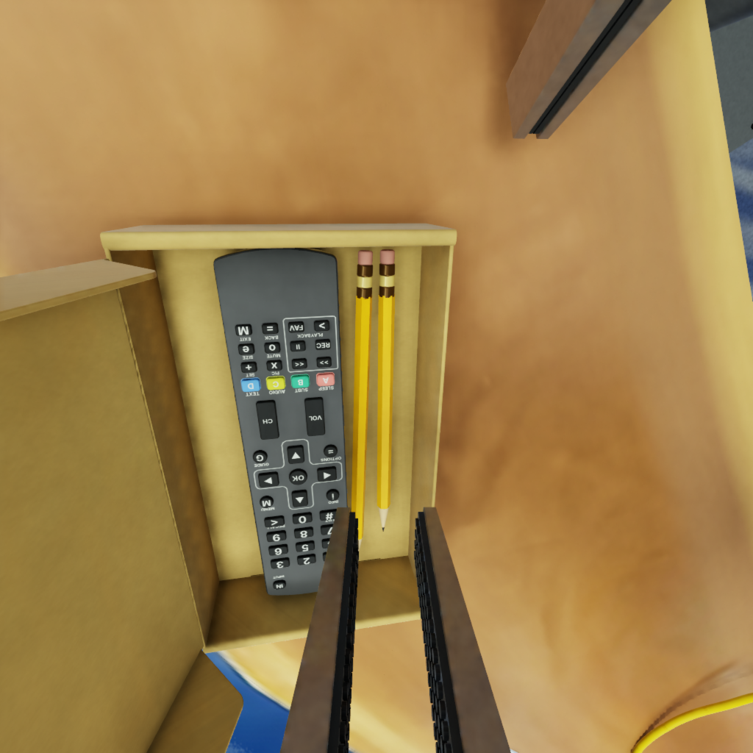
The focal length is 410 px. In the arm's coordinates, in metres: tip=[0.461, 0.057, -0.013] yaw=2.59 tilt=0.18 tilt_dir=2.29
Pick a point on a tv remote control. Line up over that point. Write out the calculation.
Tv remote control: at (305, 474)
Going straight down, the gripper lands at: (359, 430)
Gap right in the picture ≈ -0.028 m
Gap up in the picture ≈ -0.015 m
Picture right, in the arm's axes = (cos(yaw), sin(yaw)) = (cos(2.59), sin(2.59)) = (-0.852, 0.524)
Picture up, in the arm's axes = (-sin(yaw), cos(yaw)) = (-0.524, -0.852)
Move = gap right * picture right + gap up * picture up = -0.028 * (-0.852, 0.524) + (-0.015) * (-0.524, -0.852) = (0.032, -0.002) m
Goal = tip + move = (0.461, 0.057) + (0.032, -0.002) = (0.493, 0.055) m
Distance to move = sqrt(0.032^2 + (-0.002)^2) = 0.032 m
Lined up before moving (within 0.02 m)? 0.032 >= 0.02, so no
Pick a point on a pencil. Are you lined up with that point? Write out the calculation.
Pencil: at (388, 255)
Going straight down, the gripper lands at: (359, 430)
Gap right in the picture ≈ 0.014 m
Gap up in the picture ≈ 0.087 m
Picture right, in the arm's axes = (cos(yaw), sin(yaw)) = (cos(2.59), sin(2.59)) = (-0.852, 0.524)
Picture up, in the arm's axes = (-sin(yaw), cos(yaw)) = (-0.524, -0.852)
Move = gap right * picture right + gap up * picture up = 0.014 * (-0.852, 0.524) + 0.087 * (-0.524, -0.852) = (-0.058, -0.067) m
Goal = tip + move = (0.461, 0.057) + (-0.058, -0.067) = (0.403, -0.010) m
Distance to move = sqrt((-0.058)^2 + (-0.067)^2) = 0.089 m
Lined up (within 0.02 m)? 0.089 >= 0.02, so no
